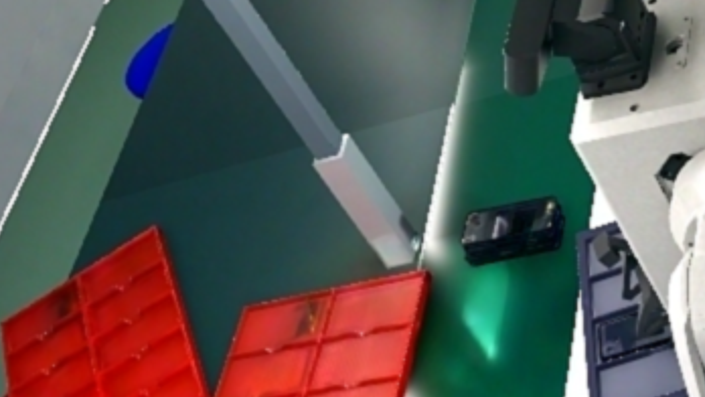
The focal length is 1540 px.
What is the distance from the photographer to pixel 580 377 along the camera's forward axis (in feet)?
7.10

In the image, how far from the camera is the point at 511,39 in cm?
132.4

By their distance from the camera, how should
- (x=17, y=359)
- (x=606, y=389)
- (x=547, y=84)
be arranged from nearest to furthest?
(x=606, y=389)
(x=547, y=84)
(x=17, y=359)

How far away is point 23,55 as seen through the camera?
109.6 cm

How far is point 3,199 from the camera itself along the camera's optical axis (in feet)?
3.39

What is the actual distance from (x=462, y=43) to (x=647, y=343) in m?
0.94

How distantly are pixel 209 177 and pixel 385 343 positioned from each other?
2.424 feet

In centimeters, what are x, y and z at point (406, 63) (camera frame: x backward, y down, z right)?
(-295.6, -25.8, 10.3)

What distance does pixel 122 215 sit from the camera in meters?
3.07

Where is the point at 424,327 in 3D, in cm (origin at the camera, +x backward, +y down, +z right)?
(-241.1, 20.2, 11.3)

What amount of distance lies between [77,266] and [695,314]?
196.3 centimetres

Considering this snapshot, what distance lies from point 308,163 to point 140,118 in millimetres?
575

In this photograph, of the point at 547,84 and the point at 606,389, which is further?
the point at 547,84

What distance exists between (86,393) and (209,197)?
46.6 centimetres

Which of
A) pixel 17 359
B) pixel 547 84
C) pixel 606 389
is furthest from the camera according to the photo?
pixel 17 359

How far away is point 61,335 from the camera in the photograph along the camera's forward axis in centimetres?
287.6

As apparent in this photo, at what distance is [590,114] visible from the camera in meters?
1.36

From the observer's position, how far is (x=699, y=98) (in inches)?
51.11

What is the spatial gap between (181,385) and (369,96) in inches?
27.19

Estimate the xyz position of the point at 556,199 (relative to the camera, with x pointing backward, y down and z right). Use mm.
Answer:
(-2404, 1, 319)

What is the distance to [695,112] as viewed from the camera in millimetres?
1298

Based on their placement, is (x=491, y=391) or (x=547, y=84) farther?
(x=547, y=84)

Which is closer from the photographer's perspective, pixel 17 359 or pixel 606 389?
pixel 606 389
